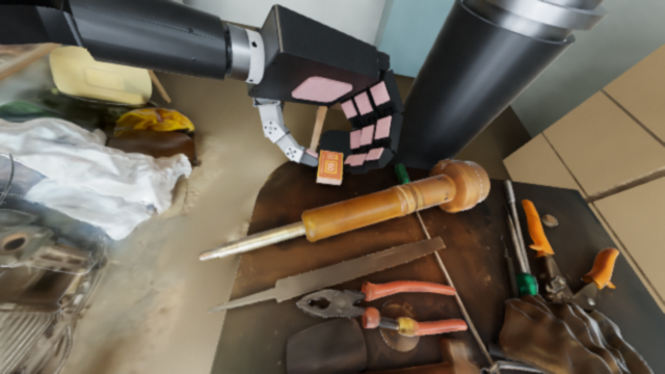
Input: Straight-line distance, the surface at (340, 55) to the surface at (539, 12)?
Output: 9.0 inches
Input: Straight-line distance, the green handled screwdriver @ (529, 282) to the red handled pliers @ (347, 310)?
Output: 10.6 inches
Input: Straight-line distance, the orange handled cutters @ (603, 261) to the orange matchbox @ (333, 172)?
Output: 18.3 inches
Input: Straight-line distance, the surface at (175, 341) to the white plastic bag @ (68, 152)?
Output: 32.1 inches
